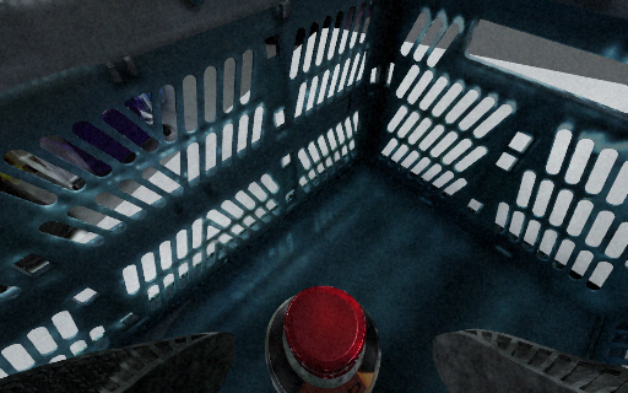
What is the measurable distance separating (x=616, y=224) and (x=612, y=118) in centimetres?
7.9

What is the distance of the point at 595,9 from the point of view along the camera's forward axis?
0.520 feet

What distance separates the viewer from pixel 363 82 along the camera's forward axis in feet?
0.914

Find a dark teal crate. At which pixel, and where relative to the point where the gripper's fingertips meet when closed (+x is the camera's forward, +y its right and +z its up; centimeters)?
(377, 227), offset (22.1, 6.3, 1.2)

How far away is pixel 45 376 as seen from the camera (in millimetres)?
51

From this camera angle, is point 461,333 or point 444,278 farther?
point 444,278

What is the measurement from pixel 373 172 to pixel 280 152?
158 mm

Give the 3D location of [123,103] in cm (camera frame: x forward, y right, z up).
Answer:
(13.9, -9.1, 4.4)

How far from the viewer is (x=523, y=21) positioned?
0.183 metres

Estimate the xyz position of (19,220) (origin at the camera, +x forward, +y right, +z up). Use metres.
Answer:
(0.134, -0.136, -0.011)

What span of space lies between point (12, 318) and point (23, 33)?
148 mm

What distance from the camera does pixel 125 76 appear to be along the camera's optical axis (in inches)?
5.24

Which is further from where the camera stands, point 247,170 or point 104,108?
point 247,170

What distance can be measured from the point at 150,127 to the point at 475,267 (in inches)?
11.69

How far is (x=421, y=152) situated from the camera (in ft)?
0.971

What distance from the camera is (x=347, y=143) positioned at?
0.321 m

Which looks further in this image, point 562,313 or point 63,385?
point 562,313

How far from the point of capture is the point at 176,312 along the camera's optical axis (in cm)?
25.9
